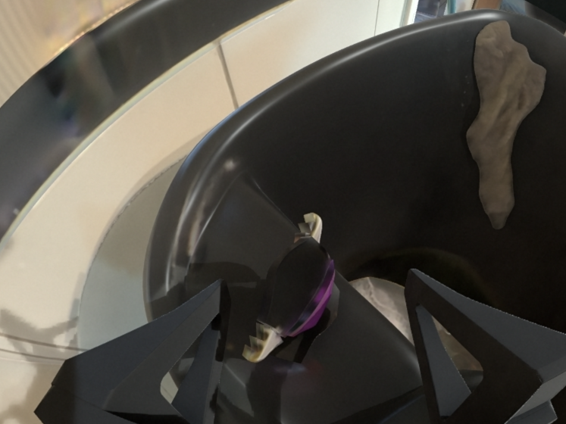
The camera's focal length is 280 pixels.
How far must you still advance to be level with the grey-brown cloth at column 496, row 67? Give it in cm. That'd be 21.9 centimetres.
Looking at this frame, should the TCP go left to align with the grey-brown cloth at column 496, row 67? no
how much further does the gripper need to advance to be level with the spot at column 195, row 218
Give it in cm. Around 4.9 centimetres to go.
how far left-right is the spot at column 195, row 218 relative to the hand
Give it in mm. It comes to 70 millimetres left.
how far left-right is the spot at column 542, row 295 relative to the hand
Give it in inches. Best guess: 12.6 inches right.
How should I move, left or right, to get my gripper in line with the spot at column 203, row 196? Should be left.
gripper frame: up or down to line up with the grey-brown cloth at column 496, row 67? You'd move up.
